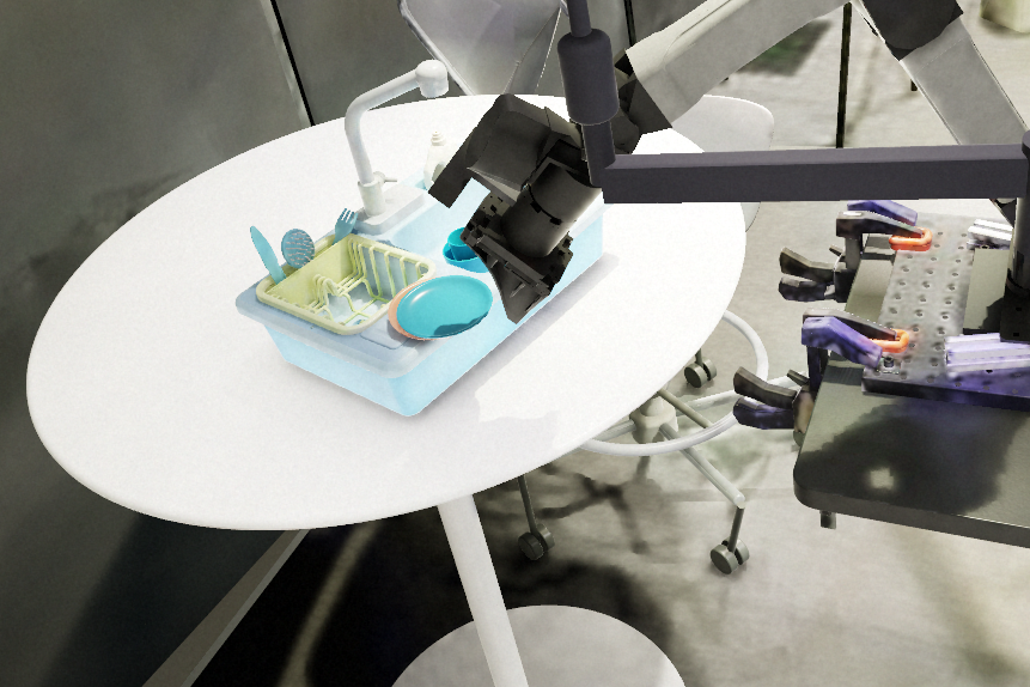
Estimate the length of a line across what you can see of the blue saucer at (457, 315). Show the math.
Real size: about 10.0 cm
Edge pixels: (397, 318), (492, 294)
Size in the image = sqrt((492 - 397)^2 + (318 - 294)^2) = 98 px
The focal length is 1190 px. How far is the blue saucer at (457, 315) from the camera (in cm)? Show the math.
Distance from the camera = focal length * real size / size in the image = 1190 * 10.0 / 98 = 121.4 cm
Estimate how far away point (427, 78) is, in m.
1.24
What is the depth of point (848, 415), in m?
1.15
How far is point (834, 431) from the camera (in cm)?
113.4
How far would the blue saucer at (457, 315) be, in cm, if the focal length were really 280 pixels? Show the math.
Distance from the camera = focal length * real size / size in the image = 280 * 10.0 / 98 = 28.6 cm
